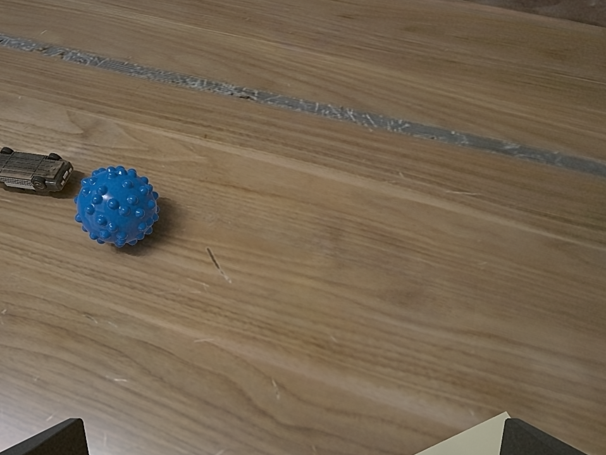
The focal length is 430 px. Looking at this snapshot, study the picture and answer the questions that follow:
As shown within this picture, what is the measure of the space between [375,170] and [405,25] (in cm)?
24.2

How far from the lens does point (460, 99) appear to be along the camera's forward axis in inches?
17.99

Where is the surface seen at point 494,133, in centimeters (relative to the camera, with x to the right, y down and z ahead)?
(19.0, -9.3, 42.9)

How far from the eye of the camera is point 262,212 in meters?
0.372

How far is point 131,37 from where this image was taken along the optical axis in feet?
1.682

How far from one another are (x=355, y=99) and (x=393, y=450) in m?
0.331

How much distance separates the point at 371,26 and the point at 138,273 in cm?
40.1

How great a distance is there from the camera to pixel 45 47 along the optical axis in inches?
19.69

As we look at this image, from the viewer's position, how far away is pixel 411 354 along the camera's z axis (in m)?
0.304

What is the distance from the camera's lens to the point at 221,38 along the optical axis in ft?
1.683

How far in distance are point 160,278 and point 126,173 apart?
3.29 inches

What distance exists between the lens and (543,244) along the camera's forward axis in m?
0.357

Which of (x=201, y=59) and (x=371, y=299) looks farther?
(x=201, y=59)

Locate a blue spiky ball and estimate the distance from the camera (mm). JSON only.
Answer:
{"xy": [122, 210], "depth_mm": 312}

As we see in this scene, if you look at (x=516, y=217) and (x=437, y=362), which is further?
(x=516, y=217)

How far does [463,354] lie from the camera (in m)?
0.304

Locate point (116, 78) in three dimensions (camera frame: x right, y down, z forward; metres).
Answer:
(-0.201, -0.161, 0.470)

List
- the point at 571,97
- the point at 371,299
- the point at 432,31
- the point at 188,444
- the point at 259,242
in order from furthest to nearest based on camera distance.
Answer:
the point at 432,31 → the point at 571,97 → the point at 259,242 → the point at 371,299 → the point at 188,444
